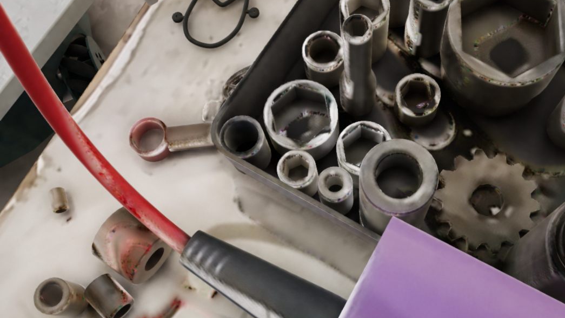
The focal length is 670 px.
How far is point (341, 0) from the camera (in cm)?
31.4
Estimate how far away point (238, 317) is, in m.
0.313
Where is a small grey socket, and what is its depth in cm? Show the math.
Position in the image: (332, 197)
Edge pixels: (317, 190), (353, 190)
Span in pixels = 353 - 317 = 36 px
Physical span: about 1.6 cm
Distance = focal length * physical span / span in pixels = 670 * 1.6 / 36 = 29.8 cm
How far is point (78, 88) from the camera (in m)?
1.149
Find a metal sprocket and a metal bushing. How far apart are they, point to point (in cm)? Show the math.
Metal sprocket: at (517, 189), depth: about 32.0 cm
Metal bushing: at (55, 300), depth: about 31.0 cm
Gap across the image: about 22.4 cm
Depth gap = 32.0 - 31.0 = 1.0 cm
Straight-line distance = sqrt(gap across the image^2 + depth gap^2) = sqrt(22.4^2 + 1.0^2) = 22.4 cm
